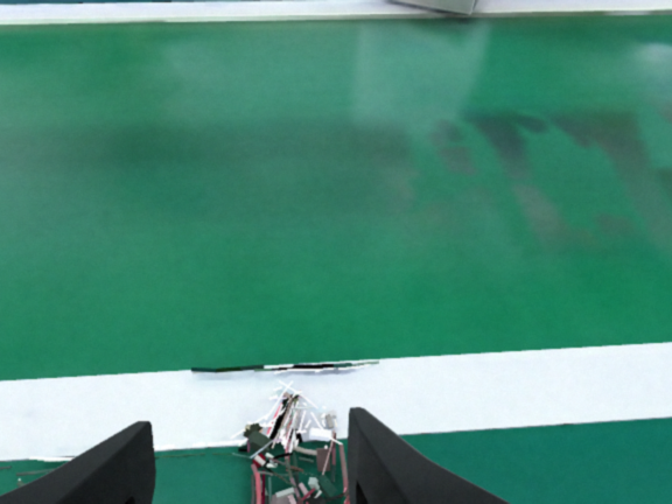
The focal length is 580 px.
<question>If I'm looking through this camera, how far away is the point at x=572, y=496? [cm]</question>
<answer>Depth: 24.9 centimeters.</answer>
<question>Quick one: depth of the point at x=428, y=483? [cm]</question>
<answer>Roughly 7.2 centimeters.</answer>
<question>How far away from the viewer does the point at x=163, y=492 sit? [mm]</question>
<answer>Roughly 236 millimeters.</answer>
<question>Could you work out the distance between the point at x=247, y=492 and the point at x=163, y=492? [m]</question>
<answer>My estimate is 0.035 meters.</answer>
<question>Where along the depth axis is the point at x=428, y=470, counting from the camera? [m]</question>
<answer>The depth is 0.077 meters.</answer>
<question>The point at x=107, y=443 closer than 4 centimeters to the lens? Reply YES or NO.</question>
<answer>NO</answer>
